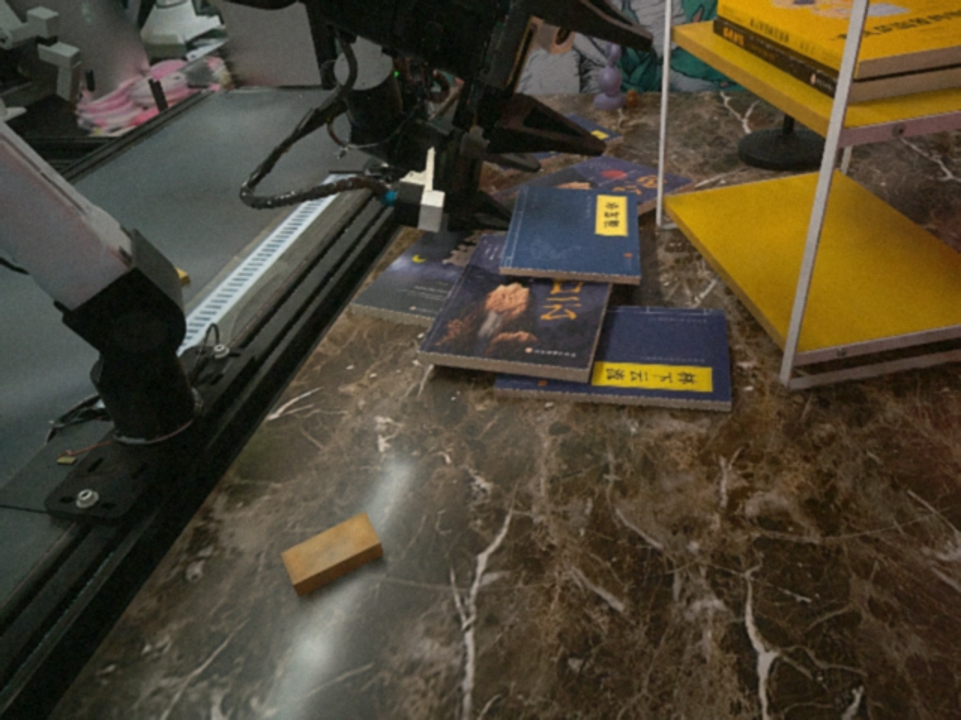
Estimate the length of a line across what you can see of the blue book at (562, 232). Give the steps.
True size ≈ 12.8 cm
Edge pixels: (509, 228), (638, 238)
Size in the image = √((638 − 509)² + (238 − 228)²) = 129 px
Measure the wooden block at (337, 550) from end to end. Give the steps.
True size ≈ 6.0 cm
Edge pixels: (288, 575), (375, 532)
Size in the image = √((375 − 288)² + (575 − 532)²) = 97 px
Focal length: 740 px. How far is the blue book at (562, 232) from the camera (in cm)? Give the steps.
Depth = focal length × true size / size in the image = 740 × 12.8 / 129 = 73.4 cm
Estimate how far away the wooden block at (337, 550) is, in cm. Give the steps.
Depth = focal length × true size / size in the image = 740 × 6.0 / 97 = 45.8 cm
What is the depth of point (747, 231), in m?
0.705
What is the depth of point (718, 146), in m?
0.972
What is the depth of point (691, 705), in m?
0.385
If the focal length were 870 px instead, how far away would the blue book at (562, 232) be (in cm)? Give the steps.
Depth = focal length × true size / size in the image = 870 × 12.8 / 129 = 86.3 cm
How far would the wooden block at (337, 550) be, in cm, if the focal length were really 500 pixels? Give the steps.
Depth = focal length × true size / size in the image = 500 × 6.0 / 97 = 30.9 cm
